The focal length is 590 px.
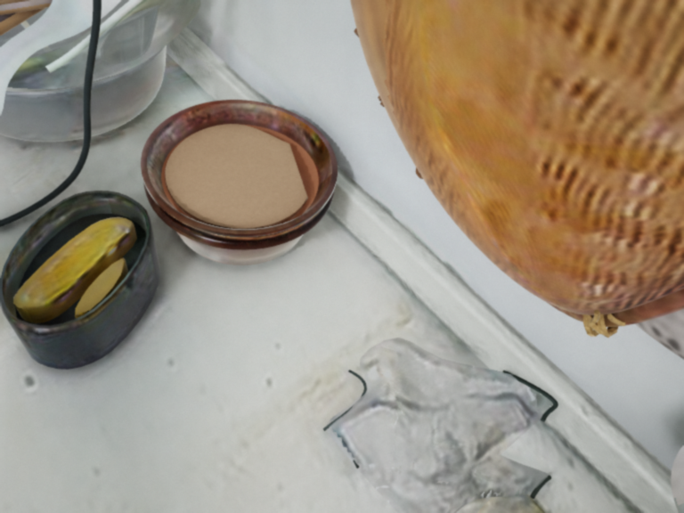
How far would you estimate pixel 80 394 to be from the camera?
44.0cm

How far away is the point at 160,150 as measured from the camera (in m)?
0.515

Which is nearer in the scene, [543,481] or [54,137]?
[543,481]

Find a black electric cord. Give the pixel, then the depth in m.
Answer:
(5, 221), 0.516 m

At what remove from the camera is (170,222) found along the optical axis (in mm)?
475

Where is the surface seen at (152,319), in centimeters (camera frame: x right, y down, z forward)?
(-15.7, 5.2, 48.6)

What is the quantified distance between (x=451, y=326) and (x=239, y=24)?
0.359m

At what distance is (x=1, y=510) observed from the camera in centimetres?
38.6

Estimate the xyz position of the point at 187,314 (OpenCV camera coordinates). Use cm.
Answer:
(-13.0, 4.9, 49.3)

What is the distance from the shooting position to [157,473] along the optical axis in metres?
0.413

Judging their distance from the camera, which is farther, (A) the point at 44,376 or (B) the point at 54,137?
(B) the point at 54,137

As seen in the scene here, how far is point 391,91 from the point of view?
30.0 cm

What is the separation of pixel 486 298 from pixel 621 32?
0.328 metres

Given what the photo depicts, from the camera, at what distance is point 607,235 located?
226 mm

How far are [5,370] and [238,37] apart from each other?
1.231 feet

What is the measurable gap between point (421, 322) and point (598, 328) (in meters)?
0.240

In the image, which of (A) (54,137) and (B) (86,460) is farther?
(A) (54,137)

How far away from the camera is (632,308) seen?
0.274m
